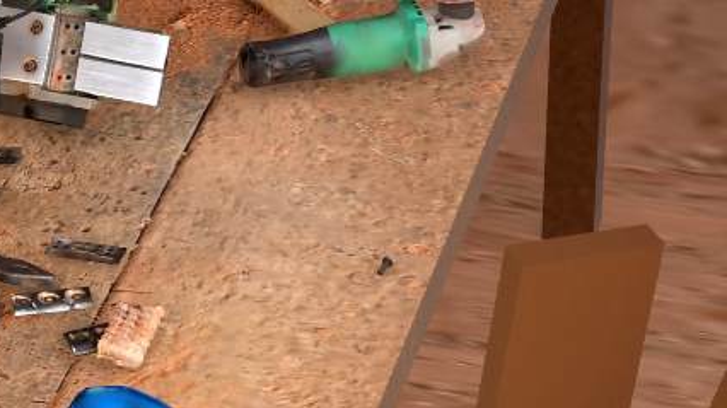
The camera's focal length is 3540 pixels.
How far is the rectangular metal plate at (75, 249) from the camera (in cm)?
401.2
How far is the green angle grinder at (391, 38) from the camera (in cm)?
420.2
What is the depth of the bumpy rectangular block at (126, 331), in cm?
369.7
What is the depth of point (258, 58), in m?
4.133
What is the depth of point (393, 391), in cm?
369.9
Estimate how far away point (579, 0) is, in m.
5.249
